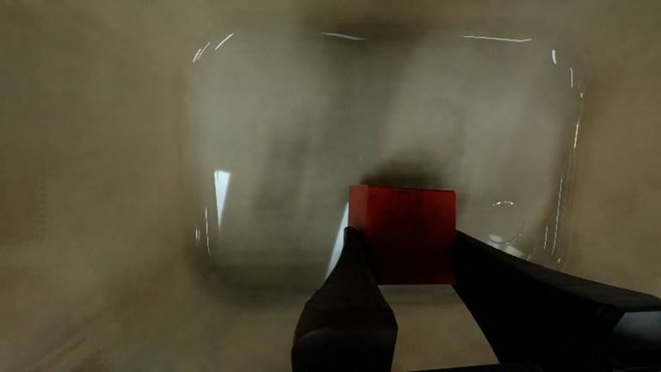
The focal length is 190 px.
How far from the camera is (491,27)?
14.3 cm

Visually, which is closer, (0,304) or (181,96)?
(0,304)

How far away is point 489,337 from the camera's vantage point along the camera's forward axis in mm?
83

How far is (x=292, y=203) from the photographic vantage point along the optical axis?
0.525 ft

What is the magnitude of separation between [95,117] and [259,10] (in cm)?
11.6

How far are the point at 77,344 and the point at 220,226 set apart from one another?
87 mm

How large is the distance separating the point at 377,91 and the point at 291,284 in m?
0.176

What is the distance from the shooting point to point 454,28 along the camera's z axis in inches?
5.70

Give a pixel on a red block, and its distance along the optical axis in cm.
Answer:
(427, 232), 9.9 cm

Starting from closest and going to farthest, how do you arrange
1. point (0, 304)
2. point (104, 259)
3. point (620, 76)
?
1. point (0, 304)
2. point (104, 259)
3. point (620, 76)

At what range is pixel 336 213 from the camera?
0.162 metres

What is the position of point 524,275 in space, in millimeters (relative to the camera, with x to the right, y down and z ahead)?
(69, 32, 69)

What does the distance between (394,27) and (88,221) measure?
0.713ft

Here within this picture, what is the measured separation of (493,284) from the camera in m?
0.080

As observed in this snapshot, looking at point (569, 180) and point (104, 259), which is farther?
point (569, 180)

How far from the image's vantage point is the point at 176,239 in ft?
0.462

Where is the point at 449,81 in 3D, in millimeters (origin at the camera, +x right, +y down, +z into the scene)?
(95, -84, 154)

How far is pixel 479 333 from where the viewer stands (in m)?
0.137
